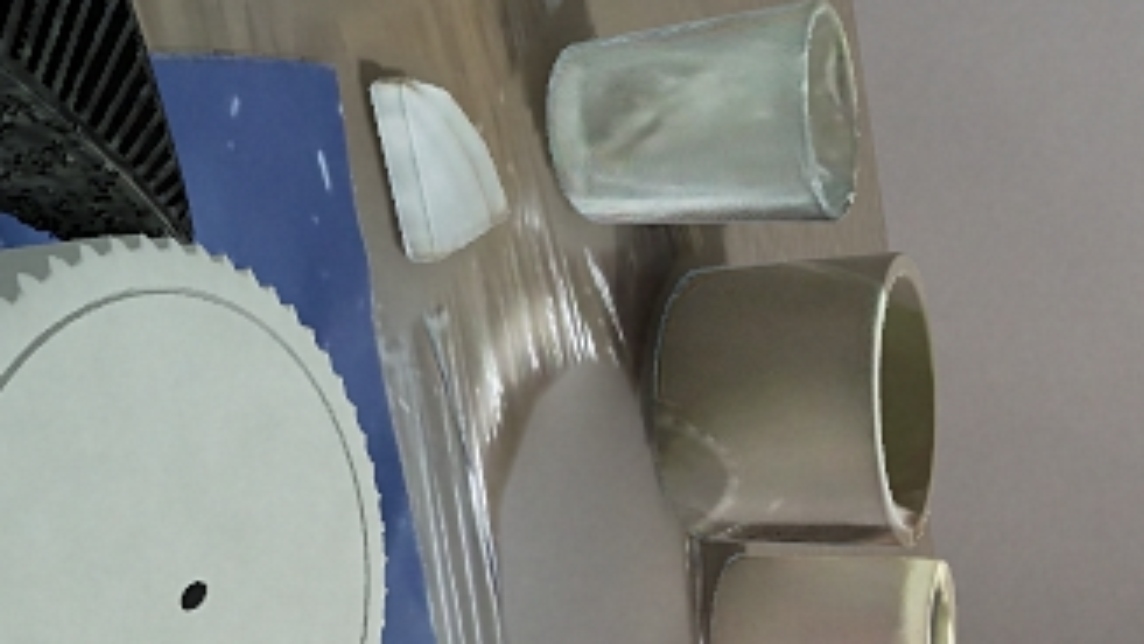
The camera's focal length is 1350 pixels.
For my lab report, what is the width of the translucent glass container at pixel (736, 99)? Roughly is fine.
5cm.
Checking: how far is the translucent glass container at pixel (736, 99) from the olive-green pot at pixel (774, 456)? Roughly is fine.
12cm.
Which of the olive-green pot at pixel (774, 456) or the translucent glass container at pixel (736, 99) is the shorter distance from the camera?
The translucent glass container.
